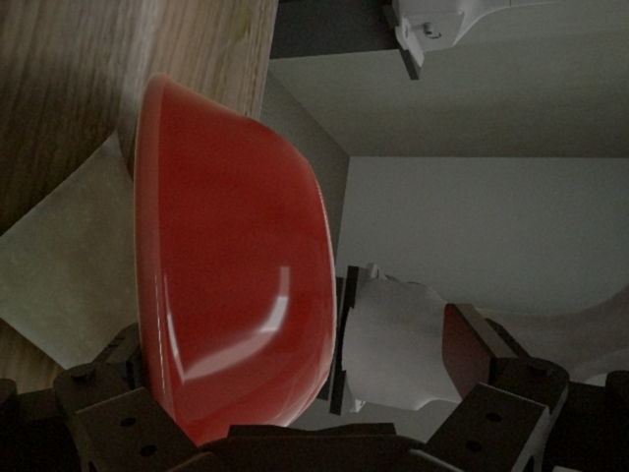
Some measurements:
> What is the true 3D distance from the spot at pixel (547, 444) to the red bowl at (274, 344)? Give it in metres. Just the number.
0.072
> From where this photo was taken, how far away is the red bowl at (274, 344)? Give it in metres. Just the number.
0.132
> What distance is the spot at pixel (547, 444) from the camera at? Give it in metres. Just the number.
0.097
